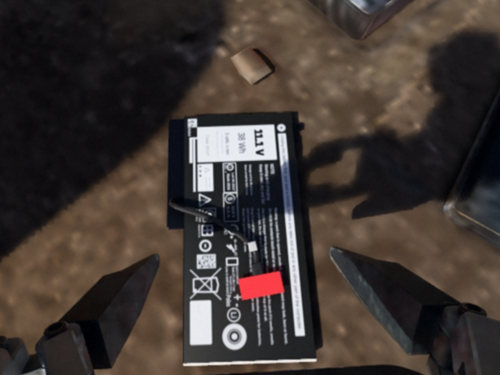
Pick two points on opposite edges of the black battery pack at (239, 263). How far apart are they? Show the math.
Real span ≈ 17.6 cm
Edge pixels: (230, 114), (245, 363)
Span in the image = √((245 - 230)² + (363 - 114)²) = 249 px
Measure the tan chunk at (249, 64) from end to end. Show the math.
Real span ≈ 2.9 cm
Edge pixels: (240, 51), (260, 79)
Span in the image = √((260 - 240)² + (79 - 51)²) = 34 px
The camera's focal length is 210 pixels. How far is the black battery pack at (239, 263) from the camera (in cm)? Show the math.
Depth = focal length × real span / span in the image = 210 × 17.6 / 249 = 14.8 cm
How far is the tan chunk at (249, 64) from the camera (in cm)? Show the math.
Depth = focal length × real span / span in the image = 210 × 2.9 / 34 = 17.9 cm
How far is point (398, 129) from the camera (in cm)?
17.2
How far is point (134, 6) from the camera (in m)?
0.197
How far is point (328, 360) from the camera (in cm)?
14.1
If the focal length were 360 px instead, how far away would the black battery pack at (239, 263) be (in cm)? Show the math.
Depth = focal length × real span / span in the image = 360 × 17.6 / 249 = 25.4 cm
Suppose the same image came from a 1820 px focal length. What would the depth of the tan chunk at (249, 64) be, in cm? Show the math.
Depth = focal length × real span / span in the image = 1820 × 2.9 / 34 = 155.2 cm
